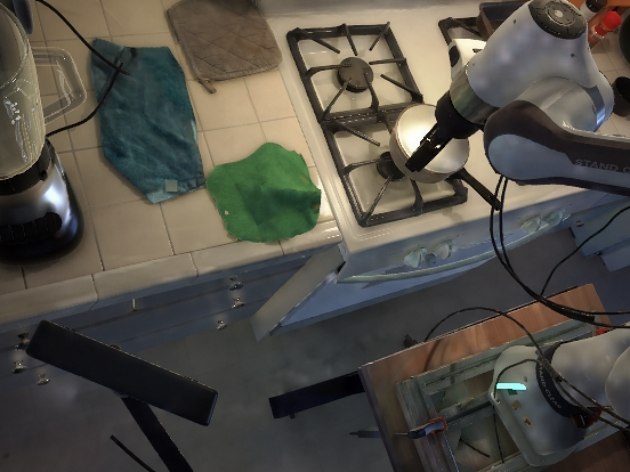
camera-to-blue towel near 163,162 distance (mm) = 915
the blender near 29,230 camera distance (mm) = 759
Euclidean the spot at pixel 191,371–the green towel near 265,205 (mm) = 964
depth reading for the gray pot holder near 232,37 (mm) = 1058
